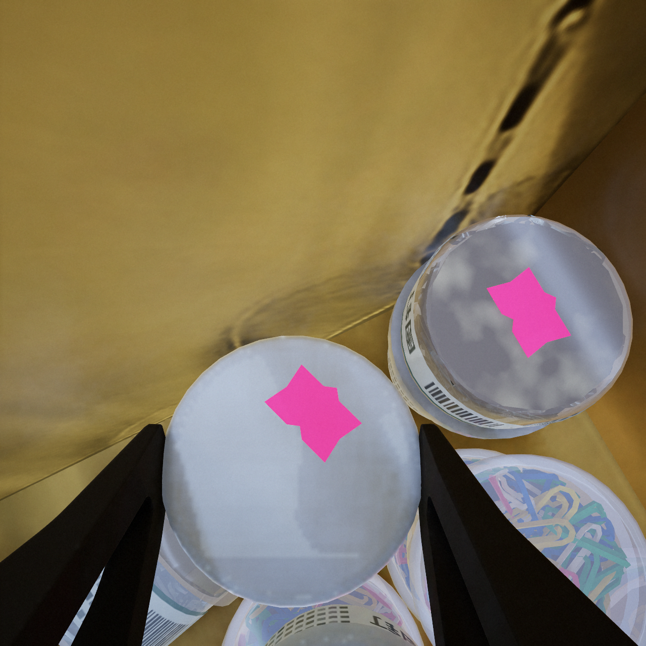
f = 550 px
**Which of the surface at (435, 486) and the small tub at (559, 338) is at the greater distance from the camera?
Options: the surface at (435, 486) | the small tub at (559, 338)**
the small tub at (559, 338)

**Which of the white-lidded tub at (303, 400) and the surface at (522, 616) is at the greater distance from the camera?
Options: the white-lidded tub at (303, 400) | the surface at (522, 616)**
the white-lidded tub at (303, 400)

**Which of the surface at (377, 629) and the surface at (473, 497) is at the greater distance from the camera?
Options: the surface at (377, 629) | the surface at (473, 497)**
the surface at (377, 629)

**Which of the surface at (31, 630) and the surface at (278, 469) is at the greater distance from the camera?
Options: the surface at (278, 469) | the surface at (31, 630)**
the surface at (278, 469)

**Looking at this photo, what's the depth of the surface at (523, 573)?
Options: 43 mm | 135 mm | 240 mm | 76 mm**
76 mm

